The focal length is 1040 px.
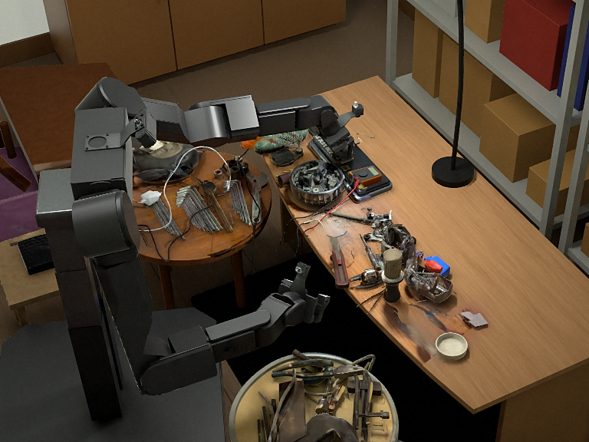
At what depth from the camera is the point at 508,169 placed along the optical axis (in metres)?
3.601

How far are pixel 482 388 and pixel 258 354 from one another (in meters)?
0.973

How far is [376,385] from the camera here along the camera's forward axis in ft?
8.176

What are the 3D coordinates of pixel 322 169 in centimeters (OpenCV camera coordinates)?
(7.7, -14.3, 288.6)

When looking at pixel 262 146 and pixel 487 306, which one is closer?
pixel 487 306

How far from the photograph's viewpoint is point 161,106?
252.2 cm

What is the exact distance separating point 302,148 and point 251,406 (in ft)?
2.962

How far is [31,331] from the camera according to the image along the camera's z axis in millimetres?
2974

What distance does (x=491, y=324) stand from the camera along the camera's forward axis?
2542mm

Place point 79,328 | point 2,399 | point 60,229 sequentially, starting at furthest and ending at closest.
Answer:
point 2,399 → point 79,328 → point 60,229

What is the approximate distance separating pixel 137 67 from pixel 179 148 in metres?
1.106

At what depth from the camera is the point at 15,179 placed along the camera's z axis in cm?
334.7

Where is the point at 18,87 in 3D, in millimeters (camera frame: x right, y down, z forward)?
(-978, -472, 3705)

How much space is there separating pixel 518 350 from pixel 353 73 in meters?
2.107

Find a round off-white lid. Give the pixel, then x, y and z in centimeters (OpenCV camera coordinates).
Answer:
[455, 344], at (38.3, 29.3, 248.8)

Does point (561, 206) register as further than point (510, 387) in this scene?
Yes

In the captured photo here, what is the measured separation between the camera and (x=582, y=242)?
3317mm

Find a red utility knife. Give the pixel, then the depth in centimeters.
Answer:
(343, 283), 264.3 centimeters

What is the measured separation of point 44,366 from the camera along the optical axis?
287.3cm

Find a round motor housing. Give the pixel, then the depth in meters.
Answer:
[326,189], 2.845 meters
